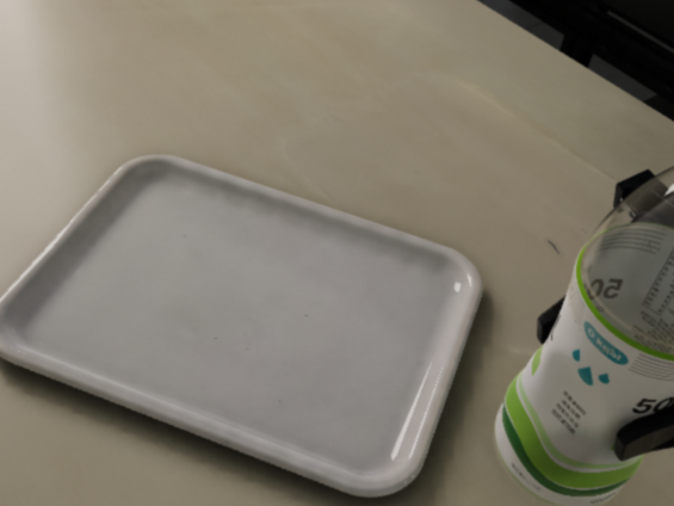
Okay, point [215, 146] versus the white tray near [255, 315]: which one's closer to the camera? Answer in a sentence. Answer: Between point [215, 146] and the white tray near [255, 315], the one that comes first in depth is the white tray near [255, 315].
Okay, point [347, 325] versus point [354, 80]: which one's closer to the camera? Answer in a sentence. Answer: Between point [347, 325] and point [354, 80], the one that comes first in depth is point [347, 325].
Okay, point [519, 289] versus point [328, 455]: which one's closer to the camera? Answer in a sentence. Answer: Between point [519, 289] and point [328, 455], the one that comes first in depth is point [328, 455].
